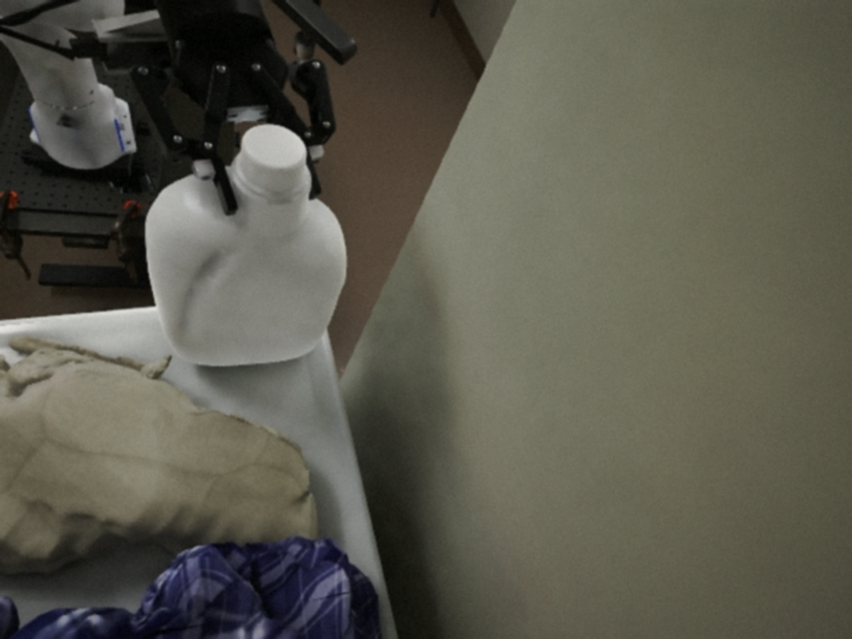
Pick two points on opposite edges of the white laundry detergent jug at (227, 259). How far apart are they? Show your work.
Real size ≈ 16.1 cm
Opposite edges: (148, 266), (345, 251)
Size in pixels = √((345 - 148)² + (266 - 251)²) = 198 px
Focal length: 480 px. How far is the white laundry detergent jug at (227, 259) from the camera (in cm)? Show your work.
Distance from the camera = focal length · real size / size in pixels = 480 · 16.1 / 198 = 39.0 cm
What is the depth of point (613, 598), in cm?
35.1
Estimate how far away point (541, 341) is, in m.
0.39
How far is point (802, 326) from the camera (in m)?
0.22
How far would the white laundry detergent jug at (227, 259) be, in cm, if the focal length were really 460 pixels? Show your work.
Distance from the camera = focal length · real size / size in pixels = 460 · 16.1 / 198 = 37.4 cm
